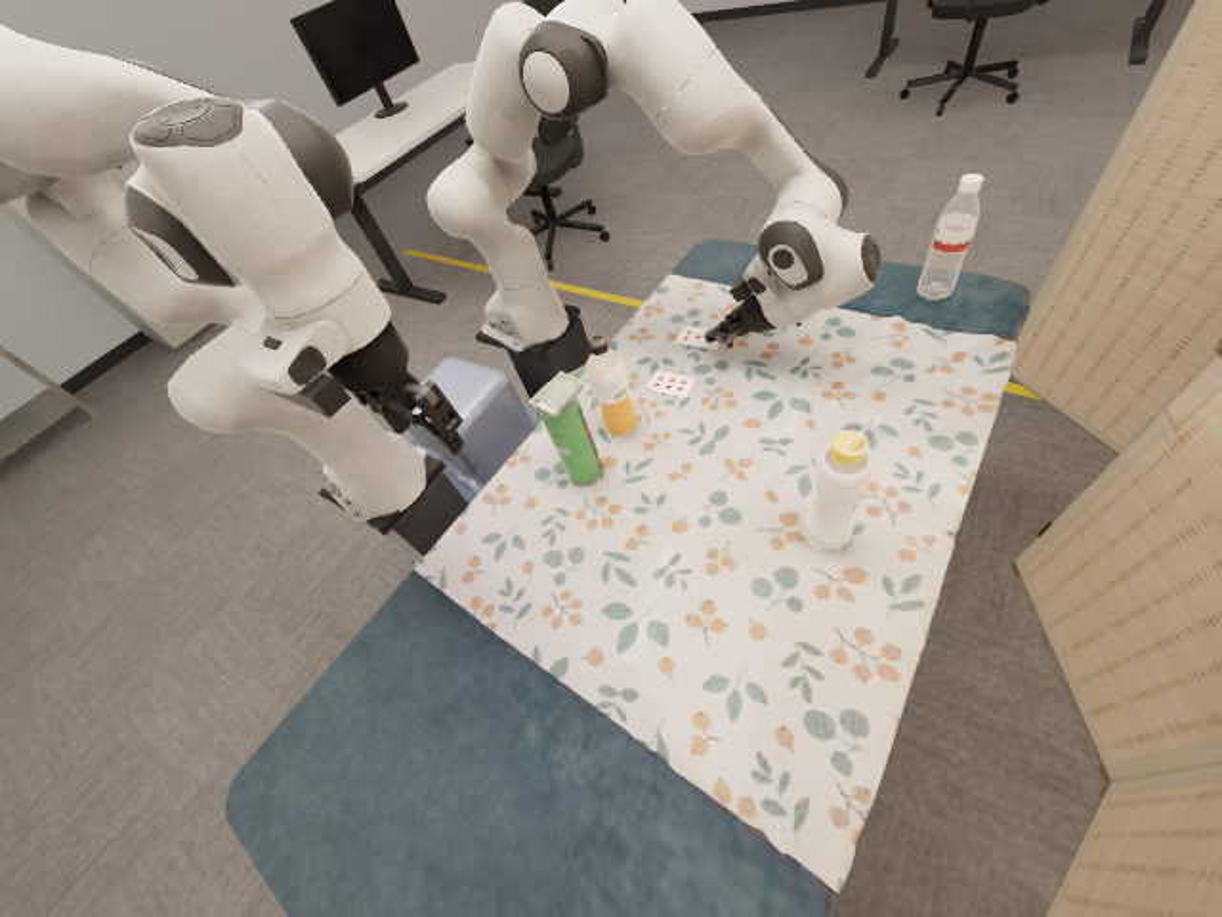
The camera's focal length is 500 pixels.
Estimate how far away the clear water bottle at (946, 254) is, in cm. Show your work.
True size ≈ 19.5 cm
Endpoints: (931, 299), (967, 193)
Size in the image = sqrt((967 - 931)^2 + (299 - 193)^2) = 112 px
Distance = focal length * true size / size in the image = 500 * 19.5 / 112 = 87.1 cm
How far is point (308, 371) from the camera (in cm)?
41.1
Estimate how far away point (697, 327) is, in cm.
107.1
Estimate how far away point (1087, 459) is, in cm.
149.0
